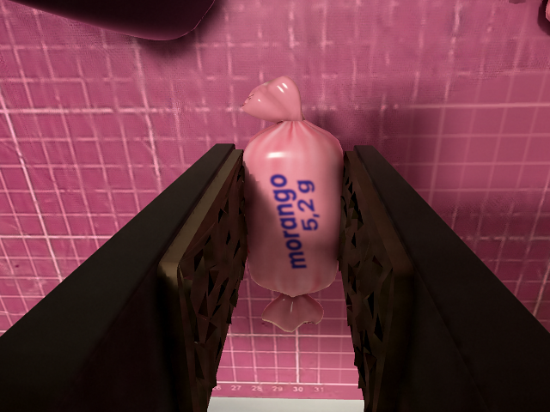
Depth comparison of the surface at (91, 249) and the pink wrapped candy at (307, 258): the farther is the surface at (91, 249).
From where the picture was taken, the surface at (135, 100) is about 127 mm away.
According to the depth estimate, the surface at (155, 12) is 95 mm from the camera.
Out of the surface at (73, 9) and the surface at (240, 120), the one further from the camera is the surface at (240, 120).
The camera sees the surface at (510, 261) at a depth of 141 mm.
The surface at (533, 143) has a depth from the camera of 122 mm.
